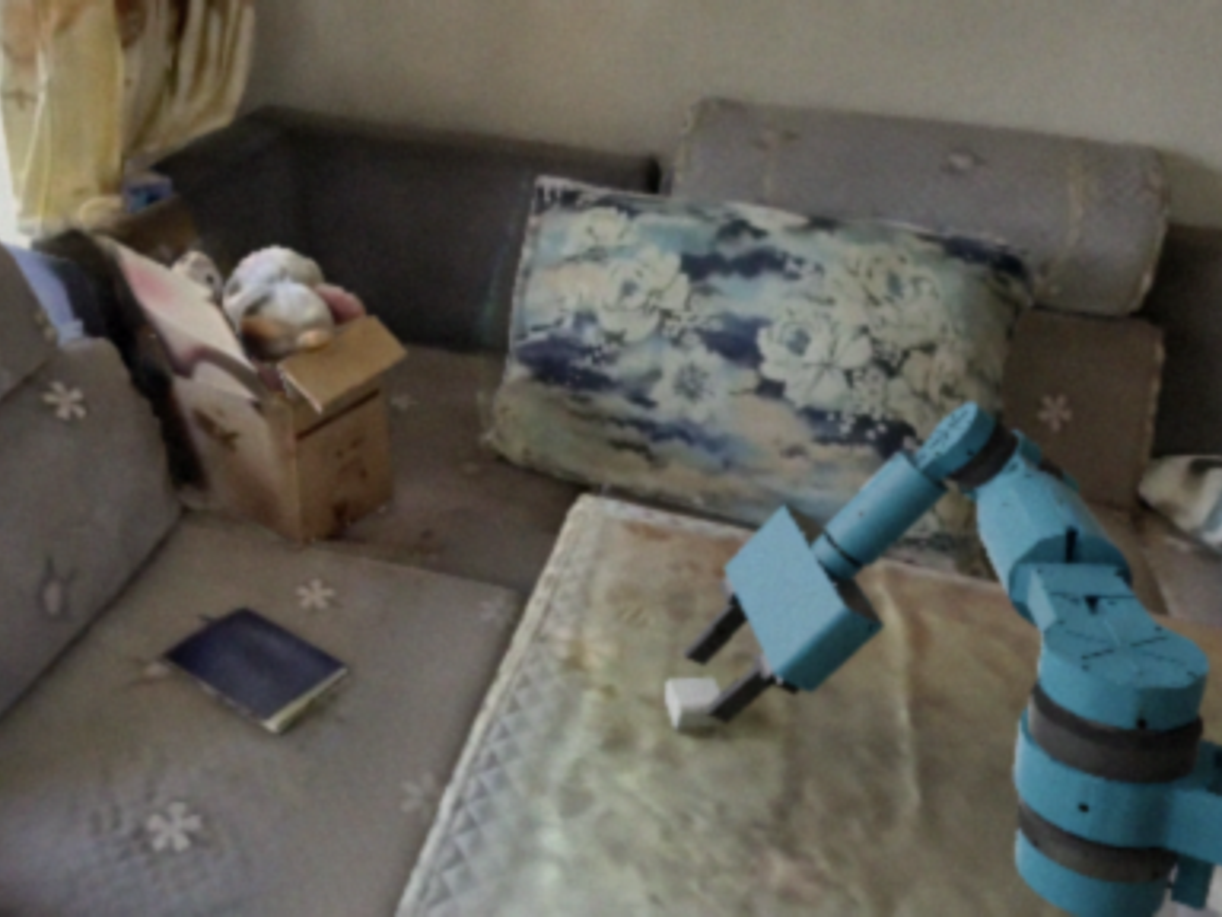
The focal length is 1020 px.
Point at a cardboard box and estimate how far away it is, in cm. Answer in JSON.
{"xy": [281, 342], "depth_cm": 147.5}
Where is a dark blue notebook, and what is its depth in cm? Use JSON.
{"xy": [275, 660], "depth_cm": 140.9}
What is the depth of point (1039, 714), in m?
0.544
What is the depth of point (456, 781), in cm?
87.1
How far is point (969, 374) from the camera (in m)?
1.648
